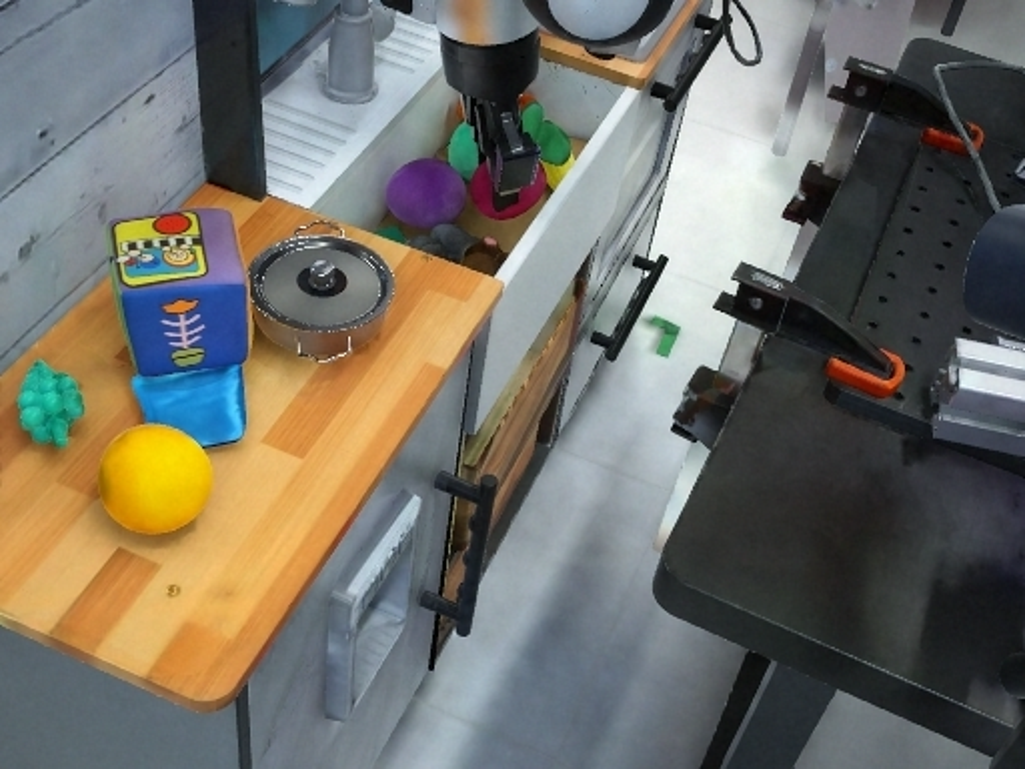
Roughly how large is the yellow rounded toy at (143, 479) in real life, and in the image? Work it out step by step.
Physical span ≈ 6.2 cm
Edges: (98, 479), (211, 479)
Span in the image = 211 − 98 = 113 px
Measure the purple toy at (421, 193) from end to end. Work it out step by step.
Physical span ≈ 6.9 cm
Edges: (386, 193), (466, 193)
Span in the image = 466 − 386 = 80 px
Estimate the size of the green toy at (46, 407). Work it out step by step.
Physical span ≈ 4.3 cm
Edges: (32, 436), (65, 373)
Span in the image = √((65 − 32)² + (436 − 373)²) = 71 px
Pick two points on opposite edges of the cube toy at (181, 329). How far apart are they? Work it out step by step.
Physical span ≈ 7.9 cm
Edges: (124, 338), (251, 320)
Span in the image = √((251 − 124)² + (338 − 320)²) = 128 px
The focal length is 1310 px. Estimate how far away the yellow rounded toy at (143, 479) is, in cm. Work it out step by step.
Depth = focal length × physical span / span in the image = 1310 × 6.2 / 113 = 71.9 cm
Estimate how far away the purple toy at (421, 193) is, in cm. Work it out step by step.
Depth = focal length × physical span / span in the image = 1310 × 6.9 / 80 = 113.0 cm
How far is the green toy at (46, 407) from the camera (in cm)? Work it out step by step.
Depth = focal length × physical span / span in the image = 1310 × 4.3 / 71 = 79.3 cm
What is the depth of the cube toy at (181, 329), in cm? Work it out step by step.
Depth = focal length × physical span / span in the image = 1310 × 7.9 / 128 = 80.9 cm
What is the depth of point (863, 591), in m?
0.630
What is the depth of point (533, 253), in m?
1.028
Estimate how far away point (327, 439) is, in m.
0.834
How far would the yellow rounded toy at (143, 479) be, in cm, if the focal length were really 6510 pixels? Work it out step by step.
Depth = focal length × physical span / span in the image = 6510 × 6.2 / 113 = 357.2 cm
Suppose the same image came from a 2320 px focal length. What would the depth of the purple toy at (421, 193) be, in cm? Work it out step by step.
Depth = focal length × physical span / span in the image = 2320 × 6.9 / 80 = 200.1 cm
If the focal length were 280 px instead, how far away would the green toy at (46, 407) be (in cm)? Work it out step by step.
Depth = focal length × physical span / span in the image = 280 × 4.3 / 71 = 17.0 cm
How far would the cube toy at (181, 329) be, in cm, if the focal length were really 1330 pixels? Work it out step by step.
Depth = focal length × physical span / span in the image = 1330 × 7.9 / 128 = 82.1 cm
